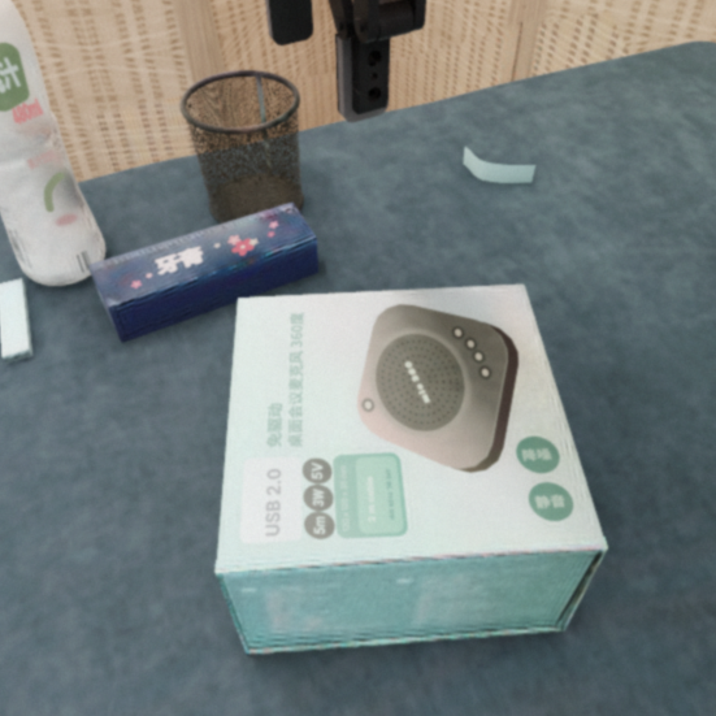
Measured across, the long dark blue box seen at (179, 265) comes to 0.061 m.
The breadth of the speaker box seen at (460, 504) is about 0.160 m.
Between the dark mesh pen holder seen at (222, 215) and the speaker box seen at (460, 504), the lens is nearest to the speaker box.
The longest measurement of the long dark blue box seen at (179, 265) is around 0.158 m.
